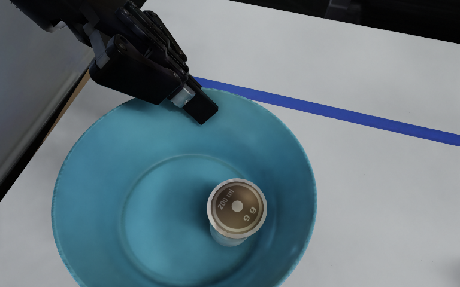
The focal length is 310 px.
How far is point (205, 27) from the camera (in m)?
0.586
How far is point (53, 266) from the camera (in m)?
0.339
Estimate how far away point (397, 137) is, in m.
0.461
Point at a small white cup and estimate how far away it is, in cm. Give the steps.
Pixel: (246, 208)
Edges: (232, 178), (242, 242)
Span in the image = sqrt((242 - 232)^2 + (242 - 178)^2) = 65 px
Actual span ≈ 4.8 cm
Depth = focal length * actual span / span in the image = 310 * 4.8 / 65 = 22.9 cm
